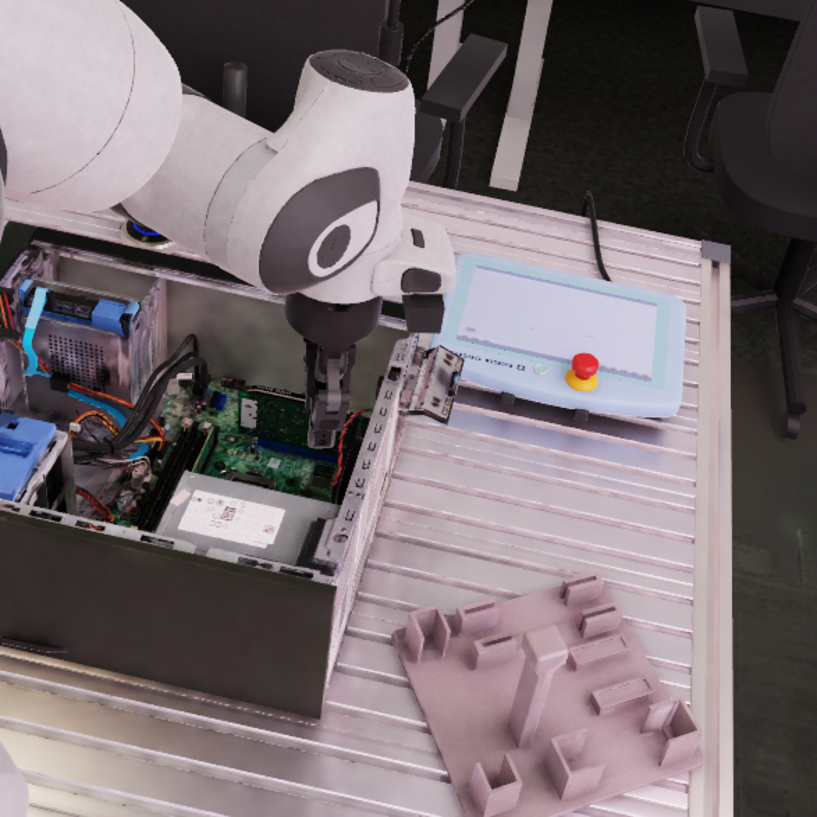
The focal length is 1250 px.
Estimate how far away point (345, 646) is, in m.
1.142
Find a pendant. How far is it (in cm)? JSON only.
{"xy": [617, 347], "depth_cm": 145.3}
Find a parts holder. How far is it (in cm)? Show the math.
Location: (599, 709)
Edges: (516, 597), (588, 805)
Apparent span = sqrt((588 - 516)**2 + (805 - 597)**2) = 220 px
True span ~ 20.9 cm
Depth = focal length * true span / apparent span = 1250 * 20.9 / 220 = 118.8 cm
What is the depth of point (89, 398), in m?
1.268
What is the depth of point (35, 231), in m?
1.268
